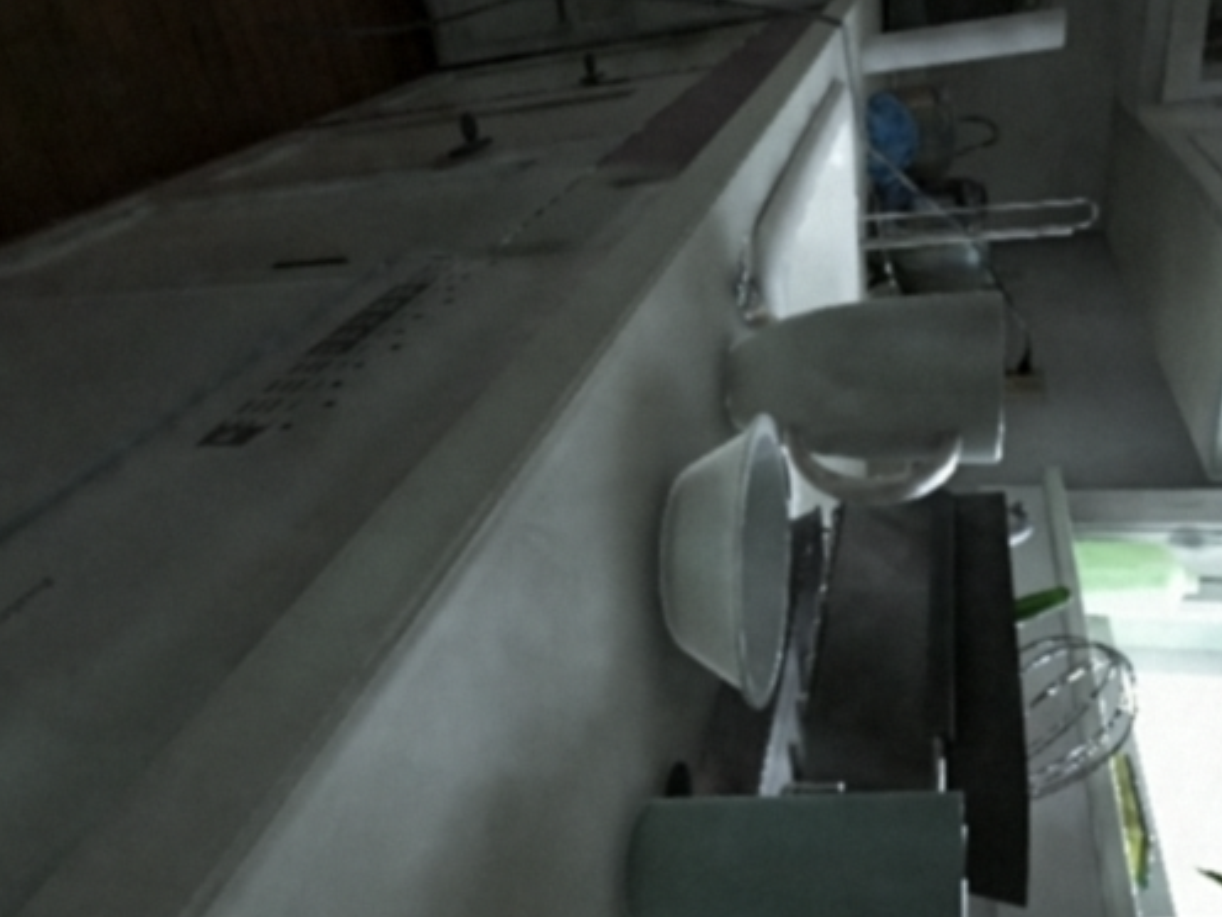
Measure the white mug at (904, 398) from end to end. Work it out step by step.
True size ~ 14.9 cm
Edges: (729, 409), (1002, 393)
Size in the image = sqrt((1002 - 729)**2 + (409 - 393)**2) = 273 px
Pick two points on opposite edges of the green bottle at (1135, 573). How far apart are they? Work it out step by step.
True size ~ 9.4 cm
Edges: (1135, 542), (1135, 615)
Size in the image = 615 - 542 = 73 px
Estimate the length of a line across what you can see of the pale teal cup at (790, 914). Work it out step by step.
True size ~ 13.0 cm
Edges: (626, 914), (963, 914)
Size in the image = 963 - 626 = 337 px
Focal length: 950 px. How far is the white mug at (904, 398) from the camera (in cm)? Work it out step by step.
Depth = focal length * true size / size in the image = 950 * 14.9 / 273 = 51.8 cm
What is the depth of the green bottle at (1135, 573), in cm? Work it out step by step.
Depth = focal length * true size / size in the image = 950 * 9.4 / 73 = 122.3 cm
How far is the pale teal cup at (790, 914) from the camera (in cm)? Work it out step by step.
Depth = focal length * true size / size in the image = 950 * 13.0 / 337 = 36.6 cm
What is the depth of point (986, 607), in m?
0.530
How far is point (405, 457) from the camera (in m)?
0.361
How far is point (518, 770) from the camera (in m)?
0.294
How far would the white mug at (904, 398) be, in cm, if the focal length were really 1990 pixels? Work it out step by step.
Depth = focal length * true size / size in the image = 1990 * 14.9 / 273 = 108.6 cm
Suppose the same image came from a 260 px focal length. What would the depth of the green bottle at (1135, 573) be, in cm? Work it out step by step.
Depth = focal length * true size / size in the image = 260 * 9.4 / 73 = 33.5 cm
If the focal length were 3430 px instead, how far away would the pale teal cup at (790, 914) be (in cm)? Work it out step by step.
Depth = focal length * true size / size in the image = 3430 * 13.0 / 337 = 132.3 cm
